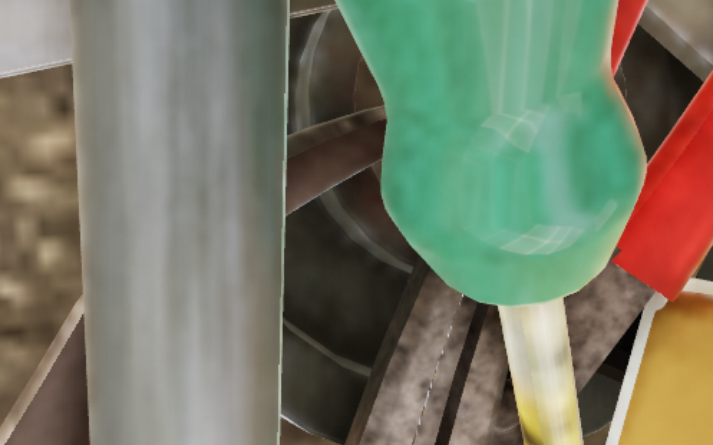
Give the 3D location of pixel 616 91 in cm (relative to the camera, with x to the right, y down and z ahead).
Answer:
(2.8, -1.4, 10.6)

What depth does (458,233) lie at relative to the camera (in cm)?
10.5

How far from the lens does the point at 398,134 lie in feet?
0.352

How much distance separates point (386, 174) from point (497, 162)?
1.6cm

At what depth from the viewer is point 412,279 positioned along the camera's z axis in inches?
5.48

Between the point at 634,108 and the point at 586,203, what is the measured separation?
0.092 meters

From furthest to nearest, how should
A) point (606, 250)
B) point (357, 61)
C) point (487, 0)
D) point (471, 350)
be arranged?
point (357, 61) → point (471, 350) → point (606, 250) → point (487, 0)

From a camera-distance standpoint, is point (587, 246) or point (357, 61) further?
point (357, 61)

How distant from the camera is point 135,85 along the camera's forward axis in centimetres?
9.7

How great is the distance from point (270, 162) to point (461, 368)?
4.9cm

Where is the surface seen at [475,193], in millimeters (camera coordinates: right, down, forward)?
(12, -3, 102)

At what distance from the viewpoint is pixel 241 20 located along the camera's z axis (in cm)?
9.8

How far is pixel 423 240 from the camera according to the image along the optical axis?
109 millimetres

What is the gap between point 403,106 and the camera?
102 mm

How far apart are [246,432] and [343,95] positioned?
0.066 meters

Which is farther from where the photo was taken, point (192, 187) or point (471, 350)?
point (471, 350)

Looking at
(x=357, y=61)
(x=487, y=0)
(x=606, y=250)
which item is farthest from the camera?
(x=357, y=61)

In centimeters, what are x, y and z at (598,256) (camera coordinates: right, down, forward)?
(2.7, 0.4, 11.0)

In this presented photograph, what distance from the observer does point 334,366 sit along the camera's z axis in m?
0.158

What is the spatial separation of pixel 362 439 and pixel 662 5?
91 millimetres

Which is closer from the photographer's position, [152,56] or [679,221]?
[152,56]

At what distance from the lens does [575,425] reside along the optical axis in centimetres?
13.8
